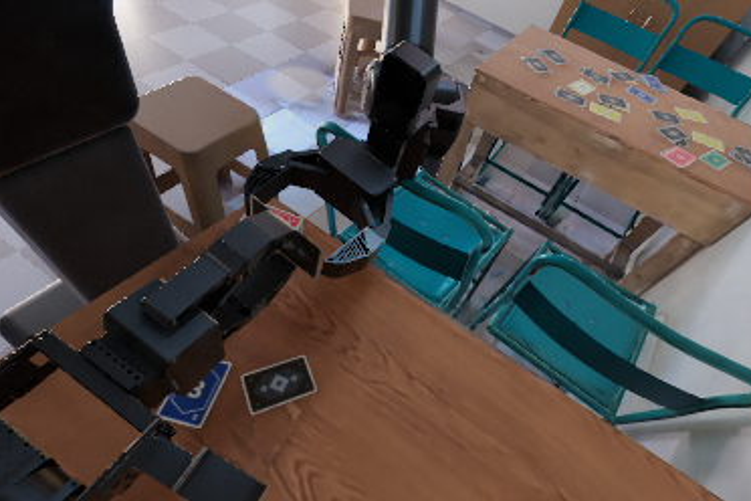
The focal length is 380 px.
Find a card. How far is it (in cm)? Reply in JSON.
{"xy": [297, 384], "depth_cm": 48.0}
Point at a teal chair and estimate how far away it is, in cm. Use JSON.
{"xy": [582, 340], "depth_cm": 65.2}
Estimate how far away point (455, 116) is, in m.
0.474
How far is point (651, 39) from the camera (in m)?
1.564
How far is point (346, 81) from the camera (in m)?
1.845
